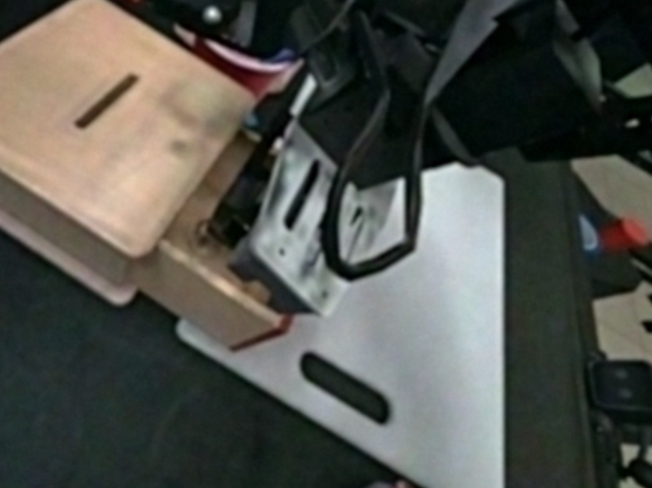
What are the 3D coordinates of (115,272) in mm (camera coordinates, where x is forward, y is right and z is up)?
(225, -140, -18)

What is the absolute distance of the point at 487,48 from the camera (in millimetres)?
135

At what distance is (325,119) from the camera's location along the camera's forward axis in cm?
15.8

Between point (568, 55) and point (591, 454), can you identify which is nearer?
point (568, 55)

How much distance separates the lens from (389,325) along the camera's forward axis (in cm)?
37.6

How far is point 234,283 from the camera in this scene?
0.981 feet

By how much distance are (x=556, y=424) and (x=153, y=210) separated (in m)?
0.411

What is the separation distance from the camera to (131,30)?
214mm

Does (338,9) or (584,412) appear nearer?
(338,9)

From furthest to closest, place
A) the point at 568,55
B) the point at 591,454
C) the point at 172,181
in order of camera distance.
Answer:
the point at 591,454, the point at 172,181, the point at 568,55

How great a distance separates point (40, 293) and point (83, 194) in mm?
119

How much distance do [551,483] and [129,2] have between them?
612mm

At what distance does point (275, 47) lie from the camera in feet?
0.423

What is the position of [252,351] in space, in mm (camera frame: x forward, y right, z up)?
(298, -63, -76)

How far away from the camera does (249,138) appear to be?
0.253 m

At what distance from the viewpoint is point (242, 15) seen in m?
0.119

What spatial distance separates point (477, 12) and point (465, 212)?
1.253ft
